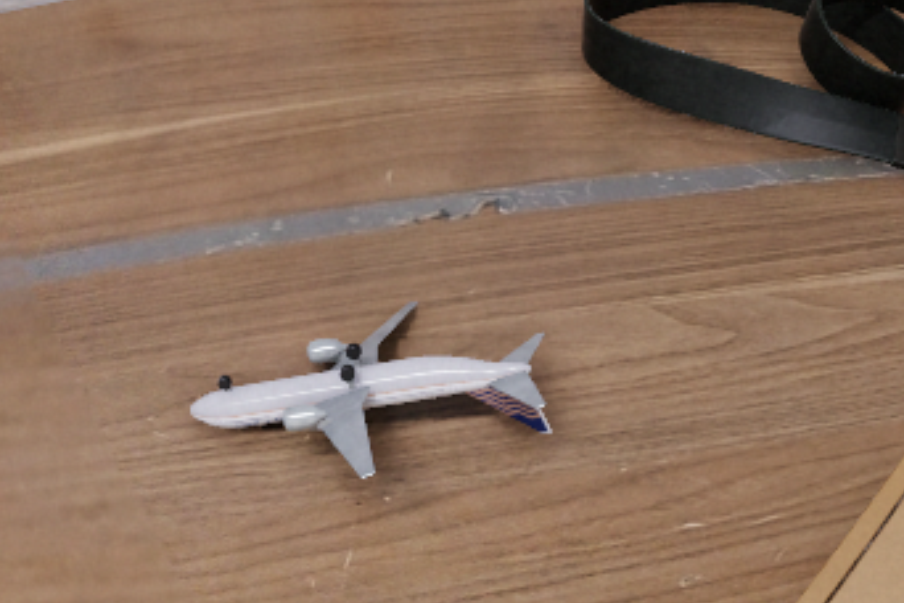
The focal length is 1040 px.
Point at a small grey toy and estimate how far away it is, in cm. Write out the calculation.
Pixel: (371, 384)
Opposite edges: (231, 428), (531, 355)
Size in pixels = √((531 - 231)² + (428 - 355)²) = 309 px
Real size ≈ 12.5 cm
Depth = focal length × real size / size in pixels = 1040 × 12.5 / 309 = 42.1 cm
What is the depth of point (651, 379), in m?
0.435
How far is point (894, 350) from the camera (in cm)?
44.5
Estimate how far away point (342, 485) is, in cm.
40.3
